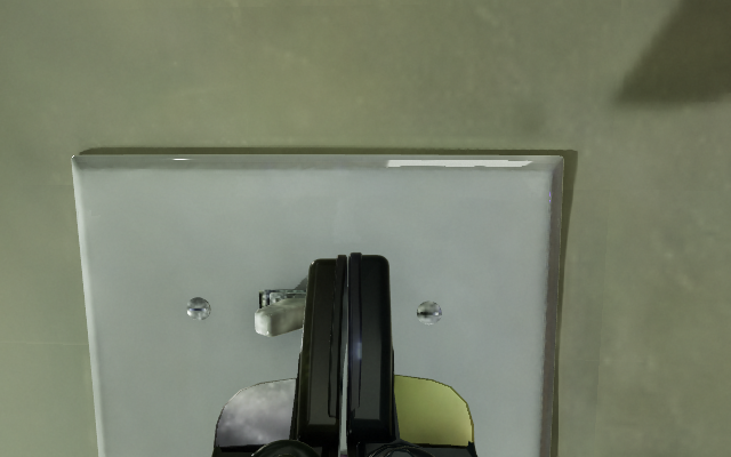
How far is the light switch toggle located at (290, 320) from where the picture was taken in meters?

Maybe 0.182 m.

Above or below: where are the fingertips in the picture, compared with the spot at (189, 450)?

The fingertips appear above the spot at (189, 450) in the picture.

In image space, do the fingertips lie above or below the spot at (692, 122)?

The fingertips appear below the spot at (692, 122) in the photo.

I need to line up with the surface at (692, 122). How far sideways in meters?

Approximately 0.082 m to the right.

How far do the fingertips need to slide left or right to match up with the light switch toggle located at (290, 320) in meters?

It comes to 0.015 m to the left.

